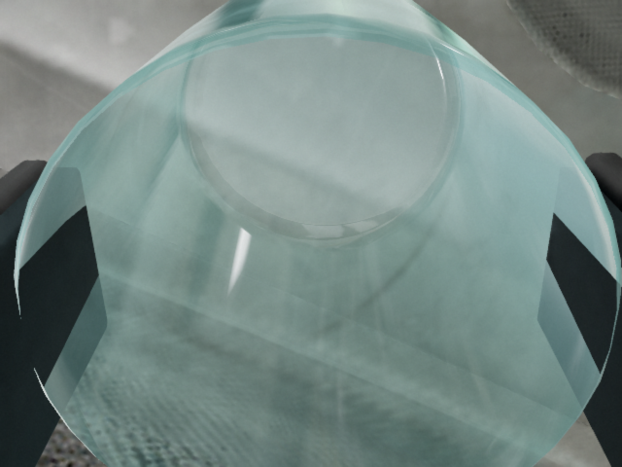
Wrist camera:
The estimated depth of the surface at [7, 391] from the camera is 2 inches.
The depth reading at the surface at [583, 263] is 3 inches.
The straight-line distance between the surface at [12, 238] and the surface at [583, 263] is 2 inches.
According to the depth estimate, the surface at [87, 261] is 3 inches from the camera.
